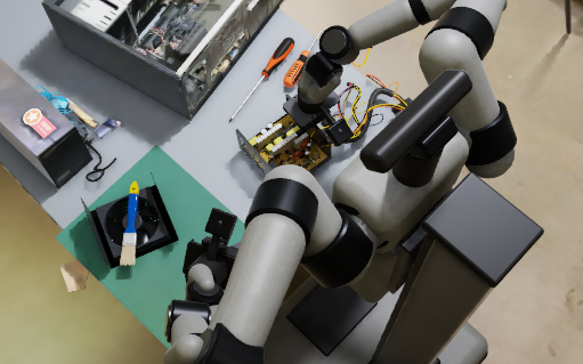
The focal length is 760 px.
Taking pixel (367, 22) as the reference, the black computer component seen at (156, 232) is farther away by 21 centimetres.
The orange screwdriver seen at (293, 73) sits 173 centimetres from the camera.
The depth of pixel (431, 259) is 112 centimetres.
